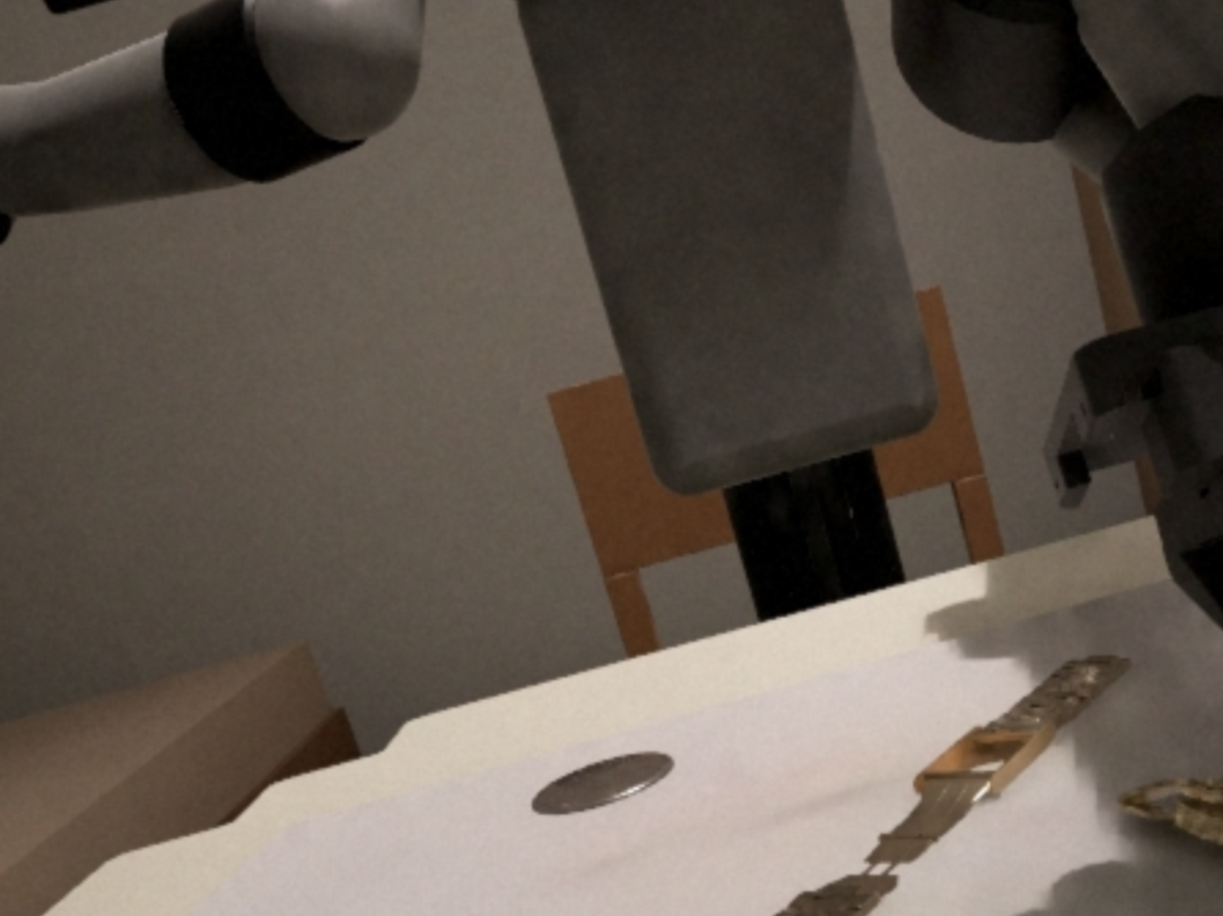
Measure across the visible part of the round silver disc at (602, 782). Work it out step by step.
Actual span ≈ 5.1 cm
Opposite edges: (532, 806), (672, 759)
Span in the image = √((672 - 532)² + (806 - 759)²) = 148 px
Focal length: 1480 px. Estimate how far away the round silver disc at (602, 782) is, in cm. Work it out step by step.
Depth = focal length · actual span / span in the image = 1480 · 5.1 / 148 = 51.0 cm
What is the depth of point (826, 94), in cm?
78.5
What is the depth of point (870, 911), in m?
0.360
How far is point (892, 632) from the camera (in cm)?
64.9
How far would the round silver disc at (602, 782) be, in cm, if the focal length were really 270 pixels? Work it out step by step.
Depth = focal length · actual span / span in the image = 270 · 5.1 / 148 = 9.3 cm
